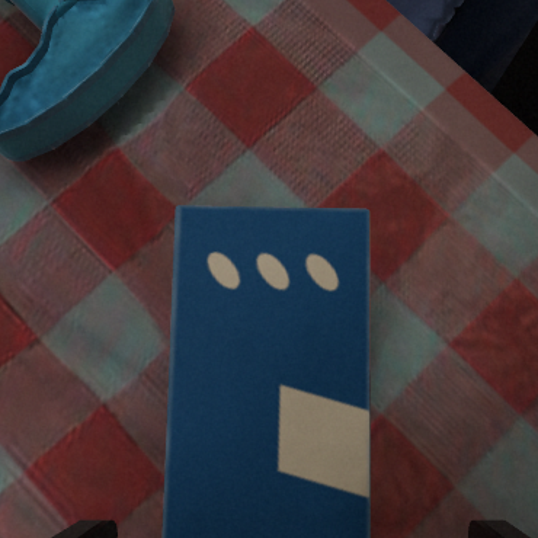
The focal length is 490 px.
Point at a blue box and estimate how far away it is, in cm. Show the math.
Location: (292, 355)
Edges: (166, 453), (370, 457)
Apparent span = sqrt((370 - 166)**2 + (457 - 453)**2) = 204 px
True span ~ 4.0 cm
Depth = focal length * true span / apparent span = 490 * 4.0 / 204 = 9.6 cm
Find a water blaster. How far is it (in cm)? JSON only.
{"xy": [70, 98], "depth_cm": 14.5}
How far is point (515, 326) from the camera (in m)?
0.159
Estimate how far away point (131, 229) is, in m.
0.162
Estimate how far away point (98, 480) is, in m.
0.152
